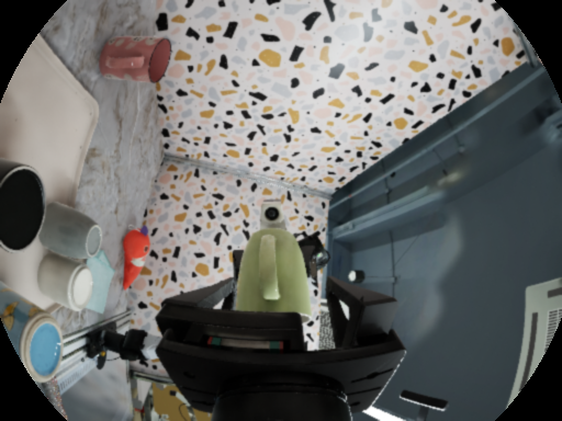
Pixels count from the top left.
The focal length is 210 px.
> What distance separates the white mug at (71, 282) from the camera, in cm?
18.0
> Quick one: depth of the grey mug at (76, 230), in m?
0.189
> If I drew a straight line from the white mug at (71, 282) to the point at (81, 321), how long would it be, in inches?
9.2
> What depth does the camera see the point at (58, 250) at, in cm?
17.5
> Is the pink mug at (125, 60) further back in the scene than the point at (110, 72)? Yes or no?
No
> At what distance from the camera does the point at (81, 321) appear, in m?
0.269
